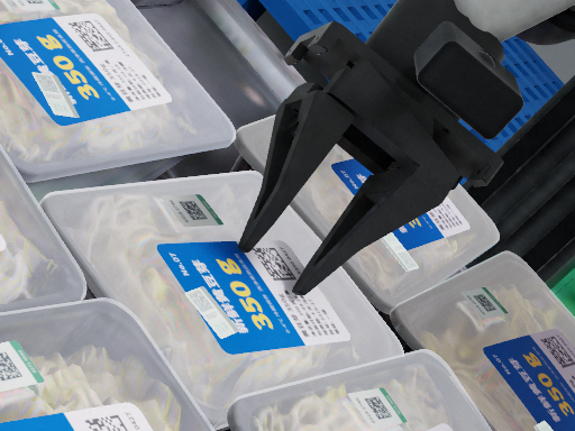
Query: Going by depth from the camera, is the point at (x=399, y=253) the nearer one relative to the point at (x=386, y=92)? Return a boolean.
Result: False
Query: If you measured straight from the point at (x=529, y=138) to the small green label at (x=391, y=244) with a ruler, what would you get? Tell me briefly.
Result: Roughly 46.3 centimetres in a straight line.
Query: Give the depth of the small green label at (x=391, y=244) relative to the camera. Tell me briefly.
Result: Somewhere near 87.9 centimetres.
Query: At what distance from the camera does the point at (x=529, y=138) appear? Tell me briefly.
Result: Close to 131.7 centimetres.
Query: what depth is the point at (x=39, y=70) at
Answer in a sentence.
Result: That's 76.7 centimetres.
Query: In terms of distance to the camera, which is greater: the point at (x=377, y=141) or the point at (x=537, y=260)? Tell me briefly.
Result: the point at (x=537, y=260)
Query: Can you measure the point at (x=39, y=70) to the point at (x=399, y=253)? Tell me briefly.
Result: Around 21.9 centimetres.
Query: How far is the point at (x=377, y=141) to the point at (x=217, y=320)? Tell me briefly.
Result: About 11.5 centimetres.
